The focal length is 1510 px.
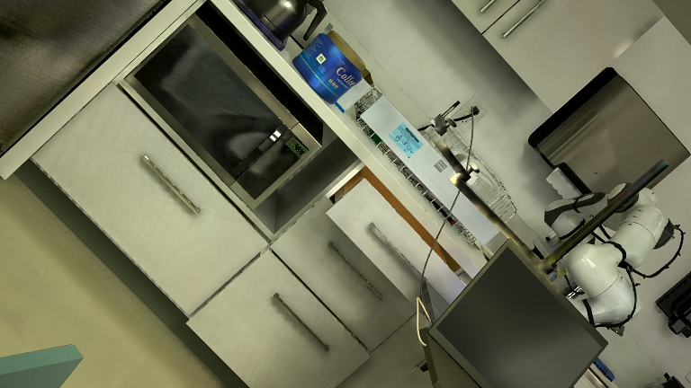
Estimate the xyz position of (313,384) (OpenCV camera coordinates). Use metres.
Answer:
(-0.097, 0.580, 4.572)

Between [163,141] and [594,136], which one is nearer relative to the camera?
[163,141]

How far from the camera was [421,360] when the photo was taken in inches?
172.83

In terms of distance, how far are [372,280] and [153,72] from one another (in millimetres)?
902

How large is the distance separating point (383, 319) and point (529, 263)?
98.1cm

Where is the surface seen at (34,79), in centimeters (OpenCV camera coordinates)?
(-85.2, -31.4, 413.0)

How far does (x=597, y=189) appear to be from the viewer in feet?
16.09

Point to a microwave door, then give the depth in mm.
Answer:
(188,99), 4429 mm

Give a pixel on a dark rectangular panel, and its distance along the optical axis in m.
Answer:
(536, 321), 3.661 m

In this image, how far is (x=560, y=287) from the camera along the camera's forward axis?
517.9cm

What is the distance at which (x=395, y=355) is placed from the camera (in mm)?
4597

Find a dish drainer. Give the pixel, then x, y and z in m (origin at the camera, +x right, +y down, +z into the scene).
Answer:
[390,124], at (0.136, -0.212, 4.588)

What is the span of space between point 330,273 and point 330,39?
702 mm

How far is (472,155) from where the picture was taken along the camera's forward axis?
5.08 metres

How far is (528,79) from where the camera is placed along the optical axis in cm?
469.3

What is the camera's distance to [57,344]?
3828 mm

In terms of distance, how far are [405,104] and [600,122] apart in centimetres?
64.9

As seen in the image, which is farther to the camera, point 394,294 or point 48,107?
point 394,294

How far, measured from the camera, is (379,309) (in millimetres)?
4556

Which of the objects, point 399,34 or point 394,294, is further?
point 399,34

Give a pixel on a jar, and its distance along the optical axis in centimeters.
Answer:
(325, 78), 437.0 centimeters
